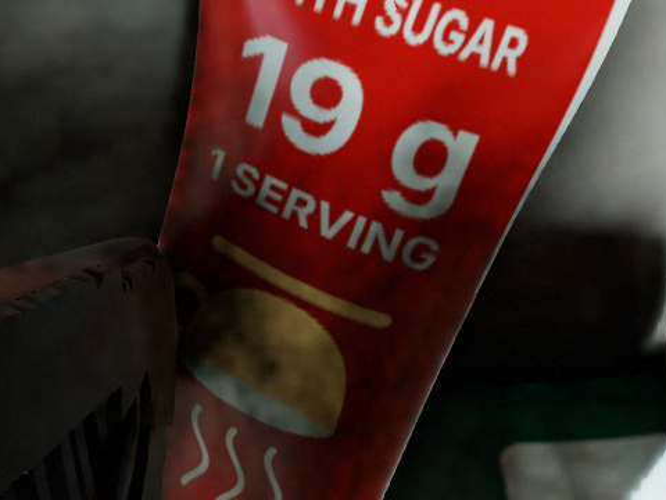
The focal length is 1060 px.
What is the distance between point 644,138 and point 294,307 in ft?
0.112

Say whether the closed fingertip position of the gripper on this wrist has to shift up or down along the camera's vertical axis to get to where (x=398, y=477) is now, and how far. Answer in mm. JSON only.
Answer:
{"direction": "down", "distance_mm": 20}

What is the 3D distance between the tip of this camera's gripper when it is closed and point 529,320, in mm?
16

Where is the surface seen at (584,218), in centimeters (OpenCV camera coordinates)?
(2.3, -0.3, 9.8)

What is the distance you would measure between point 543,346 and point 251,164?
3.9cm

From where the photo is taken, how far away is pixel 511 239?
0.100m

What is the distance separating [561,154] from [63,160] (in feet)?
0.151

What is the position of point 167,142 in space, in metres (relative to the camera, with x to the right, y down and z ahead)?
(-0.015, -0.010, 0.098)

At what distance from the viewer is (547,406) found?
102 mm

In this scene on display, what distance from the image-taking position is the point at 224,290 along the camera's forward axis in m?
0.092

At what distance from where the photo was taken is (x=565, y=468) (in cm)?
10.4

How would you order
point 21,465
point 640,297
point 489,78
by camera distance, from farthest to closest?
point 640,297, point 489,78, point 21,465

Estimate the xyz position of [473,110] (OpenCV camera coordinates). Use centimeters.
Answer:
(1.1, -1.0, 8.0)

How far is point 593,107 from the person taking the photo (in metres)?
0.092

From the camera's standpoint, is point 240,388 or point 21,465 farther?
point 240,388

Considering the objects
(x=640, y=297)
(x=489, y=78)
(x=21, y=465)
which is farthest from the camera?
(x=640, y=297)

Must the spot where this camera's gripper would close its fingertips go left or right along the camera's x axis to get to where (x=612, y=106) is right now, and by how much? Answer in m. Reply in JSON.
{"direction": "right", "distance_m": 0.017}

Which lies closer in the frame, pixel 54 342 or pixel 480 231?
pixel 54 342

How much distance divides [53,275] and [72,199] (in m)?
0.034

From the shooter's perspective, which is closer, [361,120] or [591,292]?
[361,120]

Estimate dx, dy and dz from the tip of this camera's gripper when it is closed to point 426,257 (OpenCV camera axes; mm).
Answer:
(0, -4, -10)

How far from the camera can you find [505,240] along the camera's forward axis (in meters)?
0.100

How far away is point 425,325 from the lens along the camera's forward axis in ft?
0.290

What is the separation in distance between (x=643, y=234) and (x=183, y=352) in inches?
1.73

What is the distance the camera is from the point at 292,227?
8.7cm

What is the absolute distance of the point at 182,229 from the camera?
9.3cm
